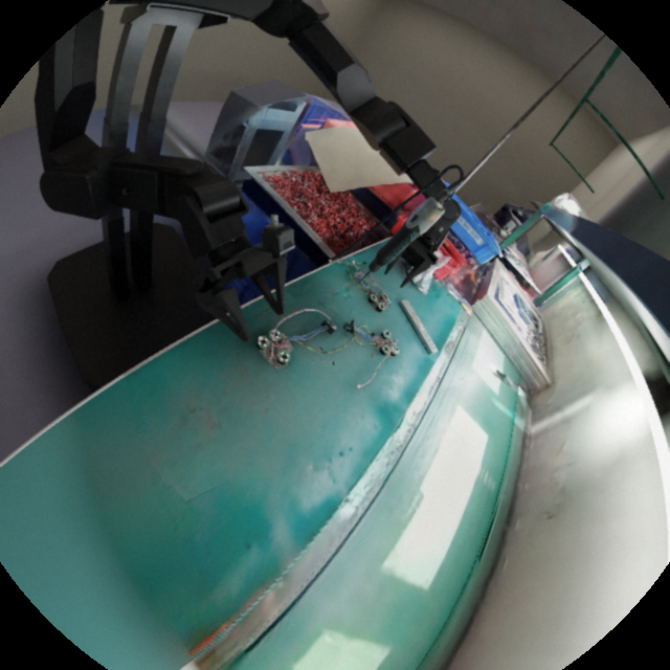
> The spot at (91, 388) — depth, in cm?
Maybe 62.5 cm.
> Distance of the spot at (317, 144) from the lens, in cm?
The depth is 83.0 cm.
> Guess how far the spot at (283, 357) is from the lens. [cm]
The spot at (283, 357) sits about 39.9 cm away.
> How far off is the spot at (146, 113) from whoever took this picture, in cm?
Around 38.1 cm.
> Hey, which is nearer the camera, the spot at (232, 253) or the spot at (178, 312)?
I'd say the spot at (232, 253).
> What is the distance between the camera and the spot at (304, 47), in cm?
Estimated at 33.3 cm.
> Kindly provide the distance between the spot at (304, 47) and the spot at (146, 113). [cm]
37.3 cm or so.
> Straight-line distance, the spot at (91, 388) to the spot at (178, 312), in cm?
Looks like 40.7 cm.
